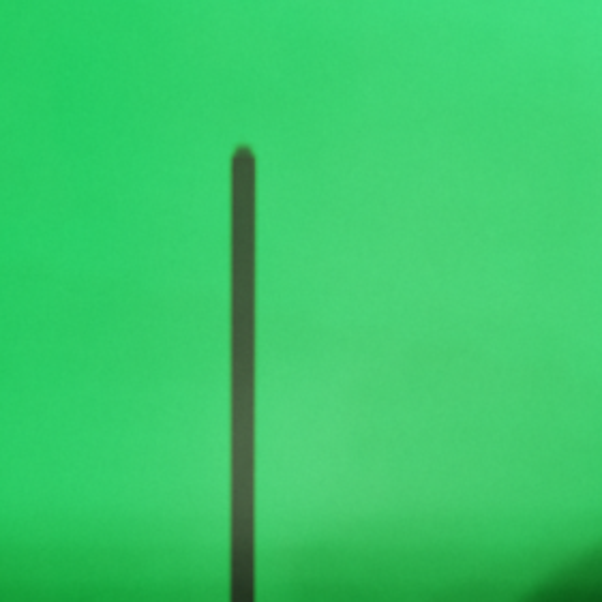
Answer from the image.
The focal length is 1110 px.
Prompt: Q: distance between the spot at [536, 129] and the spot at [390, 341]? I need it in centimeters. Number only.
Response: 1.7

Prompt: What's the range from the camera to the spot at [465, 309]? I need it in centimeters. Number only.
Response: 7.3

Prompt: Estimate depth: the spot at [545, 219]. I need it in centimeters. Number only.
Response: 7.2

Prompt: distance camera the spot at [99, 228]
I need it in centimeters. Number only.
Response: 7.3

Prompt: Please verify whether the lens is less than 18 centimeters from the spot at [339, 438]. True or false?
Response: true

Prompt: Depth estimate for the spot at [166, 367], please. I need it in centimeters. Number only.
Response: 7.4

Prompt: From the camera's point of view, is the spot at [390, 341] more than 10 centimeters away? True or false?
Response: false

